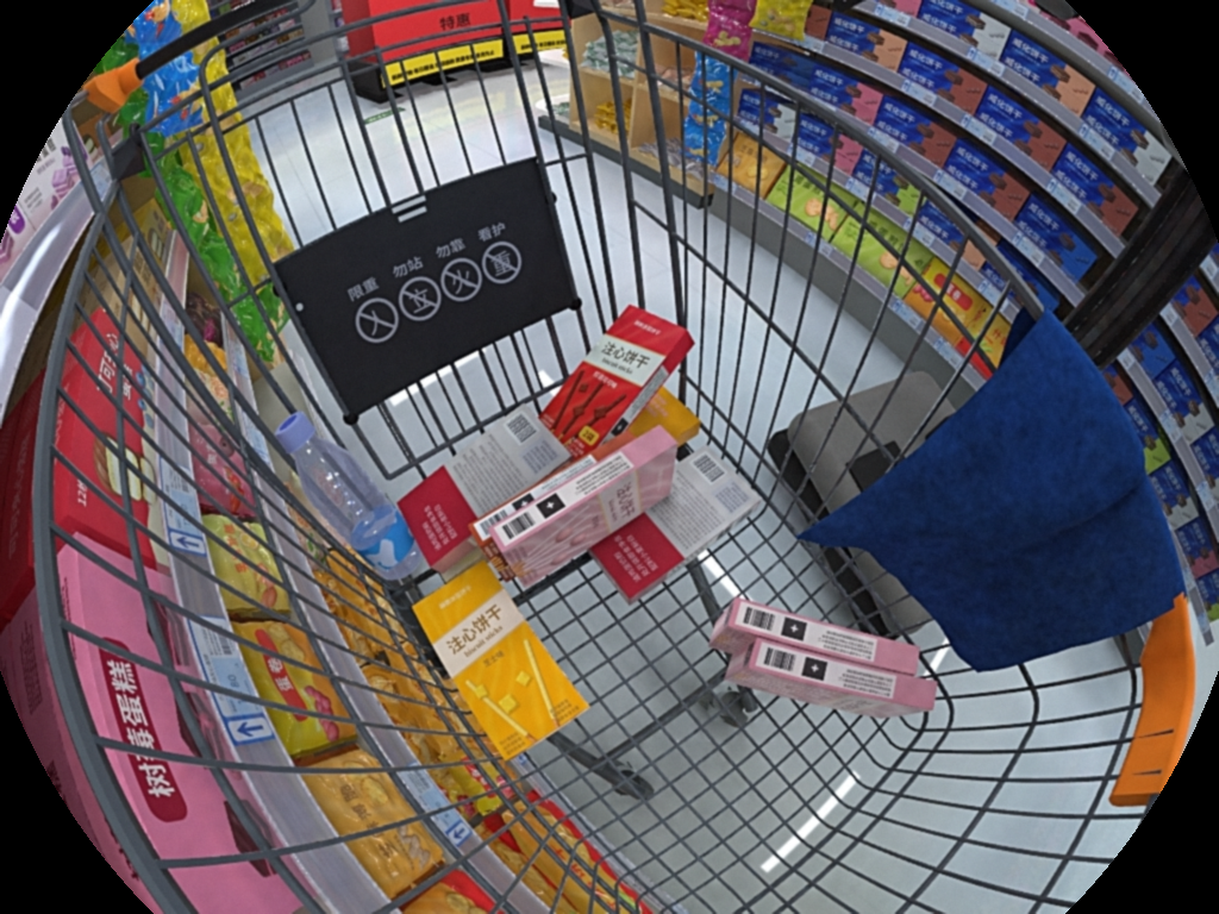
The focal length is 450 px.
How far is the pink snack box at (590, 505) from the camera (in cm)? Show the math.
True size ≈ 15.4 cm
Opposite edges: (505, 559), (676, 452)
Apparent size = √((676 − 505)² + (559 − 452)²) = 202 px
Distance from the camera = focal length × true size / apparent size = 450 × 15.4 / 202 = 34.3 cm
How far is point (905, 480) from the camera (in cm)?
20.2
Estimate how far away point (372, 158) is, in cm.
24.7
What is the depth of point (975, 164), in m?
0.64
